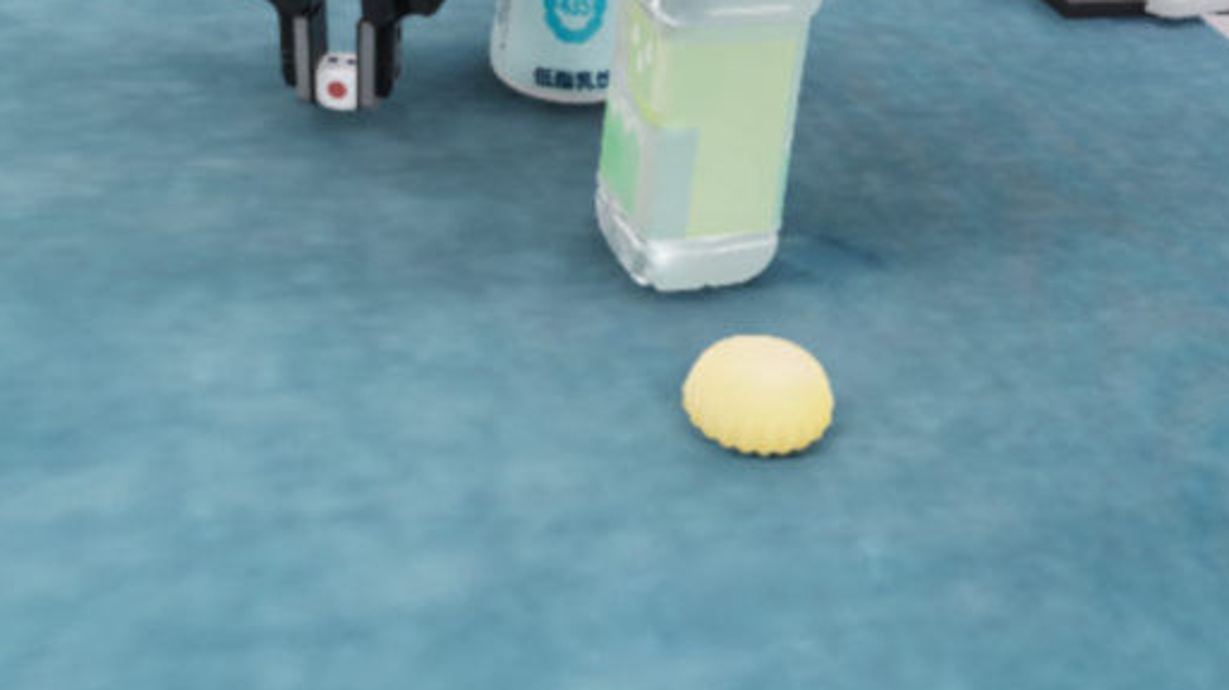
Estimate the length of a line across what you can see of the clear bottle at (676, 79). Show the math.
Physical size ~ 6.7 cm
Opposite edges: (608, 74), (799, 88)
Apparent size = sqrt((799 - 608)**2 + (88 - 74)**2) = 192 px
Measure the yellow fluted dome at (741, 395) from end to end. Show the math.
Physical size ~ 4.5 cm
Opposite edges: (685, 395), (831, 395)
Apparent size = 831 - 685 = 146 px
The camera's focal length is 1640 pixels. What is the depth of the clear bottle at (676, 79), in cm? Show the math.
Distance from the camera = focal length * physical size / apparent size = 1640 * 6.7 / 192 = 57.2 cm
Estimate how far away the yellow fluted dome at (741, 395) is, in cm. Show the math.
Distance from the camera = focal length * physical size / apparent size = 1640 * 4.5 / 146 = 50.5 cm
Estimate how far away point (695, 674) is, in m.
0.418
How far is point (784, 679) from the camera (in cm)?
42.0
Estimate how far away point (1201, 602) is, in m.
0.464
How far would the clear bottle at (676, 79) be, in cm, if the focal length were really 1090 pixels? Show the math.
Distance from the camera = focal length * physical size / apparent size = 1090 * 6.7 / 192 = 38.0 cm
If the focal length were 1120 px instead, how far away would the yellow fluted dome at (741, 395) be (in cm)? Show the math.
Distance from the camera = focal length * physical size / apparent size = 1120 * 4.5 / 146 = 34.5 cm
